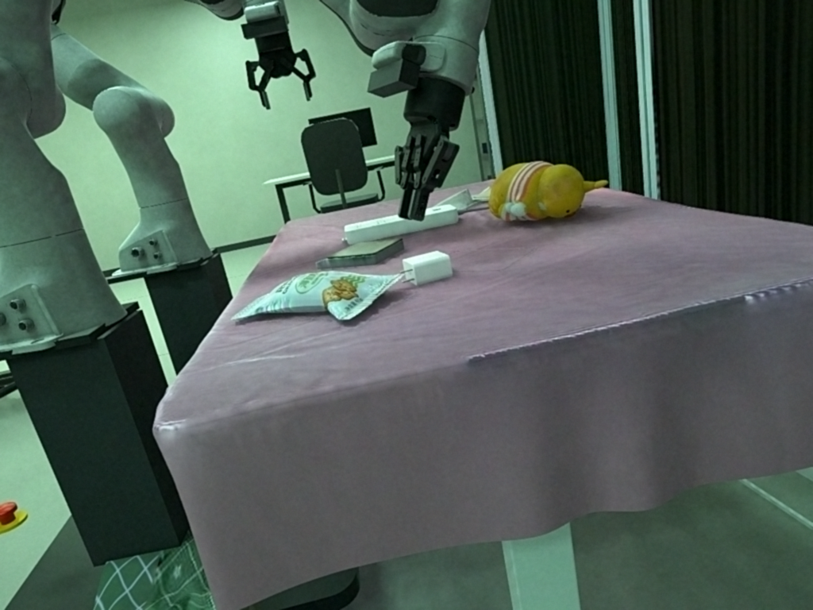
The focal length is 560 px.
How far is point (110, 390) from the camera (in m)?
0.799
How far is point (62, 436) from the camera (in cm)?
81.4
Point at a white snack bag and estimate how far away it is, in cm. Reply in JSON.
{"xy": [358, 291], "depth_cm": 66.1}
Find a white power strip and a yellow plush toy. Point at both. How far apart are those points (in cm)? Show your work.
White power strip: at (369, 233), depth ≈ 110.6 cm
Yellow plush toy: at (534, 190), depth ≈ 92.5 cm
Gap in the image plane ≈ 29.1 cm
Depth gap = 110.6 - 92.5 = 18.1 cm
Distance = √(gap in the image plane² + depth gap²) = √(29.1² + 18.1²) = 34.3 cm
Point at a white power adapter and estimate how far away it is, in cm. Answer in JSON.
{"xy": [424, 274], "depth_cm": 71.0}
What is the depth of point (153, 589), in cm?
83.0
